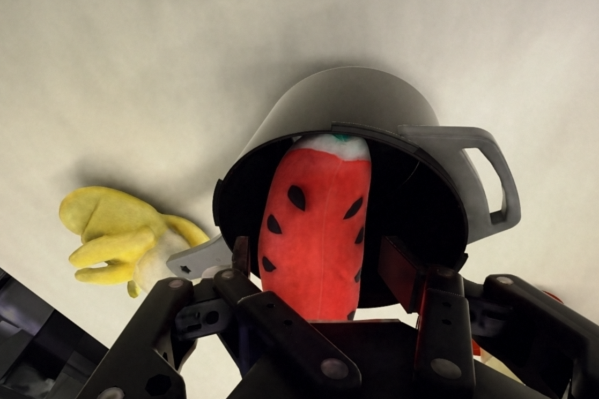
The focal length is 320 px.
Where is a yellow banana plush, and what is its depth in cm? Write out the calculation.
Position in the image: (119, 234)
Edges: (107, 285), (144, 201)
Apparent size = √((144 - 107)² + (285 - 201)²) = 92 px
Real size ≈ 6.9 cm
Distance = focal length × real size / apparent size = 320 × 6.9 / 92 = 24.0 cm
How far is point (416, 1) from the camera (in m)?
0.159
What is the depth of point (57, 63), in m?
0.208
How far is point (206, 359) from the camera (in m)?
0.458
